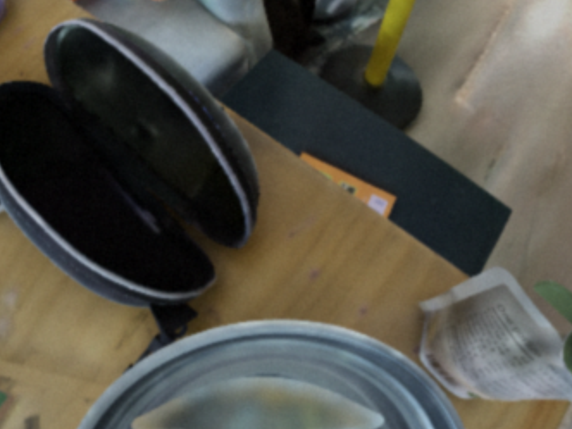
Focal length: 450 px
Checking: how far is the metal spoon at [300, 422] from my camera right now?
Seen from the camera, the metal spoon at [300, 422] lies at a depth of 41 mm.

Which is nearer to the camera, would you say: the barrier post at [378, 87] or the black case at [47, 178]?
Measured from the camera, the closer of the barrier post at [378, 87] and the black case at [47, 178] is the black case.

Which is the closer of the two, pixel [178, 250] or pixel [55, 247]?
In the depth comparison of pixel [178, 250] and pixel [55, 247], the closer one is pixel [55, 247].

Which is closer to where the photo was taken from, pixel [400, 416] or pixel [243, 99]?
Between pixel [243, 99] and pixel [400, 416], the nearer to the camera turns out to be pixel [400, 416].

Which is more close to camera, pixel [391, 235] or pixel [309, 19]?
From the camera's viewpoint, the closer of pixel [391, 235] and pixel [309, 19] is pixel [391, 235].

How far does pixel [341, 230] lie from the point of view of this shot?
The range from the camera to pixel [341, 230] is 239 mm.

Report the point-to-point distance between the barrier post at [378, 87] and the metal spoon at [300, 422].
The straight-line distance between the barrier post at [378, 87] and the metal spoon at [300, 422] is 1352 mm.

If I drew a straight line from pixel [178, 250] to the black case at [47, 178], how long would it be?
Going straight from pixel [178, 250] to the black case at [47, 178] covers 84 mm.

